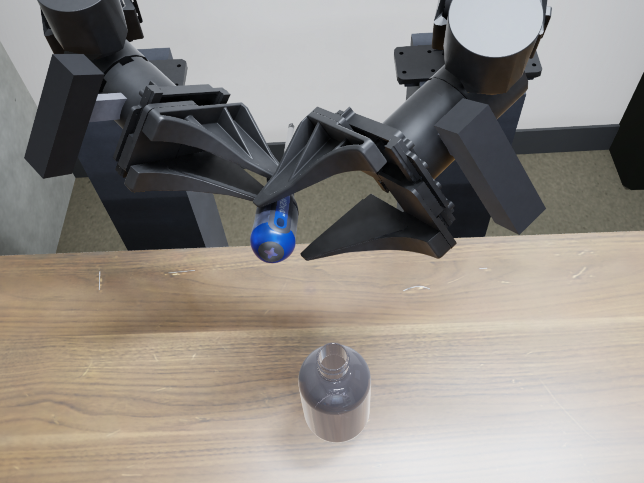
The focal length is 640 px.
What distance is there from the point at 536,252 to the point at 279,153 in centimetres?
128.4

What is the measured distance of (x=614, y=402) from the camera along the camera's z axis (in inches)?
24.45

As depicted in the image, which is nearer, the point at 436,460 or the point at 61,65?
the point at 61,65

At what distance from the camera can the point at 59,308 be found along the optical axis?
708 mm

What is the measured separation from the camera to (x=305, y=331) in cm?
67.9

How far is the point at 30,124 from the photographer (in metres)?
1.71

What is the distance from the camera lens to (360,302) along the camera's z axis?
69.5 cm

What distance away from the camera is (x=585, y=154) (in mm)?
1947

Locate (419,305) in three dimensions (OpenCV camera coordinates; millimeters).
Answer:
(105, 69, 690)

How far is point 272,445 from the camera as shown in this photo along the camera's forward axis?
24.10 inches

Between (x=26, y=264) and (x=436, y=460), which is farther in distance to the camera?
(x=26, y=264)

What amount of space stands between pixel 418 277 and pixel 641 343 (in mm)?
235

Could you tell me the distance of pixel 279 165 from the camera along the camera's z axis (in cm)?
48.8

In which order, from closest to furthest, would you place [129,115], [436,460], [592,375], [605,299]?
[129,115] < [436,460] < [592,375] < [605,299]

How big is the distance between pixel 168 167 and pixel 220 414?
10.26 inches

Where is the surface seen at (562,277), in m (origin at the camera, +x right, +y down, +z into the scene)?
(0.264, 0.040, 0.701)

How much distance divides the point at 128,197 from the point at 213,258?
353 millimetres

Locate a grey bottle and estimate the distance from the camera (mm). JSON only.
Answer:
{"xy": [326, 397], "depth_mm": 523}
